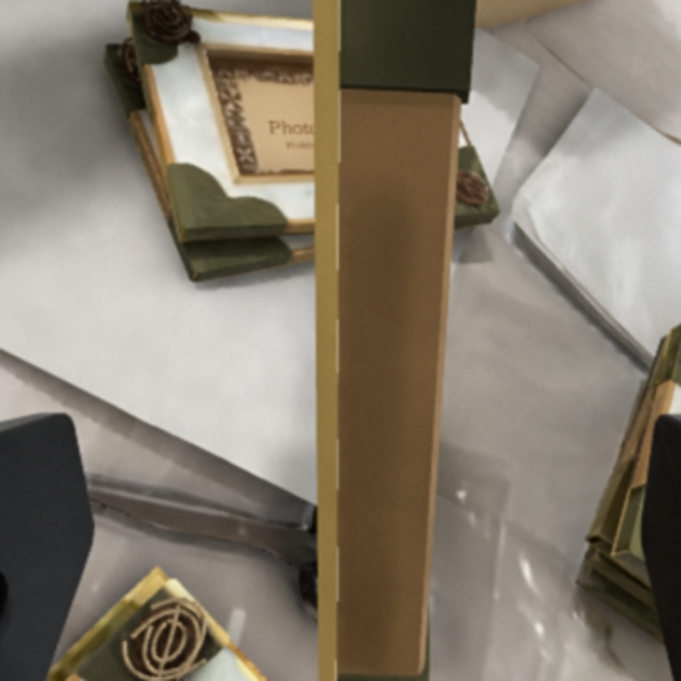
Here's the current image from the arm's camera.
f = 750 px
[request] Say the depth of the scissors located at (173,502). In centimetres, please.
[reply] Approximately 41.4 cm.
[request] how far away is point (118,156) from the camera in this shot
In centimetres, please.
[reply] 49.9 cm.
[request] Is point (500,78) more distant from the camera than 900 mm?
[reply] Nope.
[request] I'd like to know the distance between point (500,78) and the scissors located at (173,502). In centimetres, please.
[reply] Around 47.1 cm, point to point.
